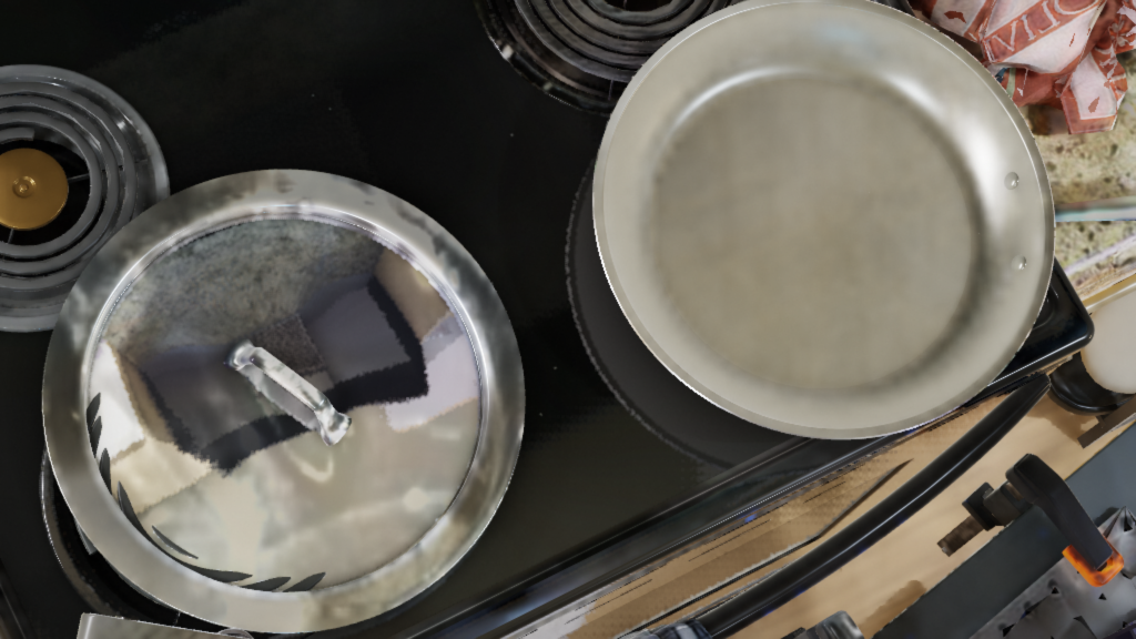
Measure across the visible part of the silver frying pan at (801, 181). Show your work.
Physical size ≈ 31.7 cm
Endpoints: (644, 61), (1003, 370)
Apparent size = √((1003 - 644)² + (370 - 61)²) = 474 px
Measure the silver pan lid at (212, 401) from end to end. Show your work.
Physical size ≈ 31.2 cm
Endpoints: (42, 401), (524, 401)
Apparent size = 524 - 42 = 482 px
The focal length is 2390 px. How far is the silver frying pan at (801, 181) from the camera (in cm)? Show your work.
Depth = focal length · physical size / apparent size = 2390 · 31.7 / 474 = 159.8 cm
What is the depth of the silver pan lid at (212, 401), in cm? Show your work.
Depth = focal length · physical size / apparent size = 2390 · 31.2 / 482 = 154.7 cm
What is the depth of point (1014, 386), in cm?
169.5
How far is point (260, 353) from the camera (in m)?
1.52
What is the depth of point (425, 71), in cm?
165.9
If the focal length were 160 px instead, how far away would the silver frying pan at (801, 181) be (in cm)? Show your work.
Depth = focal length · physical size / apparent size = 160 · 31.7 / 474 = 10.7 cm
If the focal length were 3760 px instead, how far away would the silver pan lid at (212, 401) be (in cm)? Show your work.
Depth = focal length · physical size / apparent size = 3760 · 31.2 / 482 = 243.4 cm
